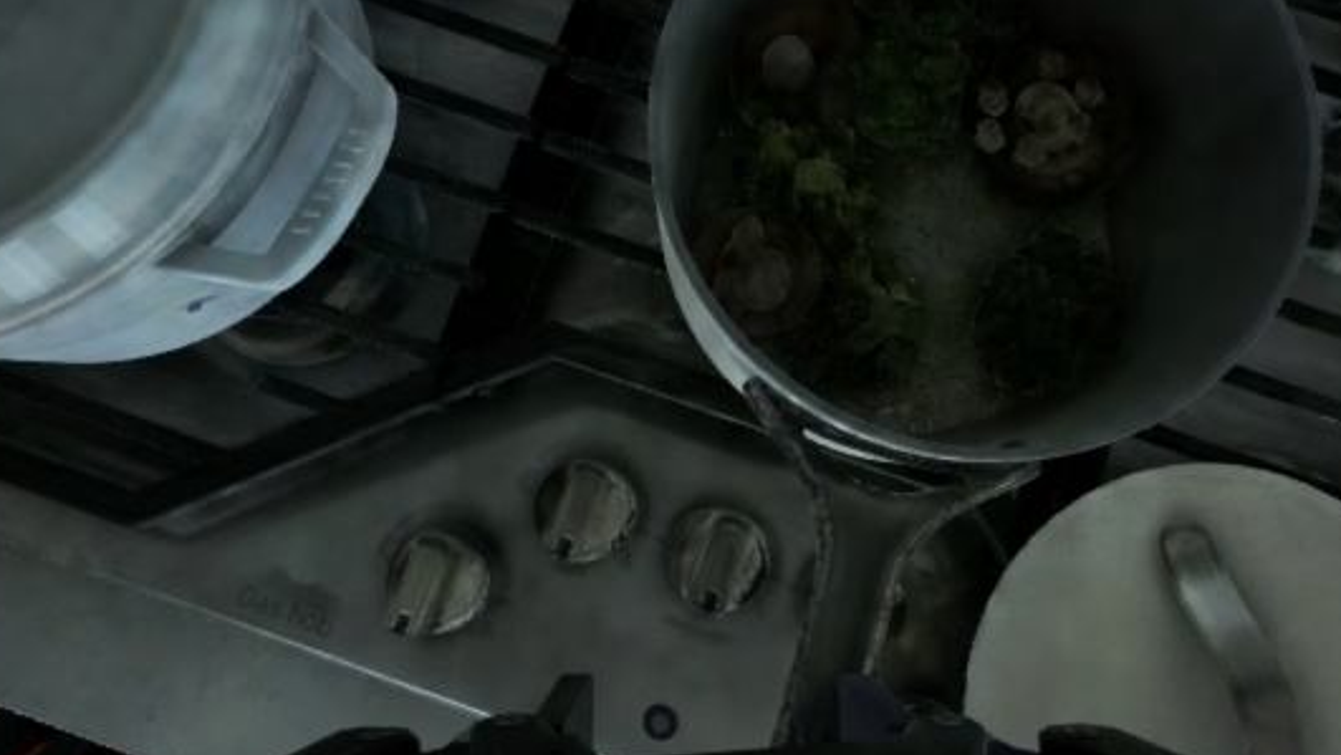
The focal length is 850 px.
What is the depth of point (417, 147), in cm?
42.8
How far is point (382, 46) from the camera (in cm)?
43.5
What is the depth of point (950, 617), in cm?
38.2
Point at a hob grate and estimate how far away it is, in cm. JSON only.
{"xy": [380, 415], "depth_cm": 35.1}
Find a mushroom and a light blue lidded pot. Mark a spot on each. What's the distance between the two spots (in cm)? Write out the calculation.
Mushroom: pixel (1051, 89), depth ~ 31.2 cm
Light blue lidded pot: pixel (309, 200), depth ~ 25.5 cm
Gap in the image plane ~ 25.3 cm
Depth gap = 31.2 - 25.5 = 5.7 cm
Distance = sqrt(gap in the image plane**2 + depth gap**2) = sqrt(25.3**2 + 5.7**2) = 25.9 cm
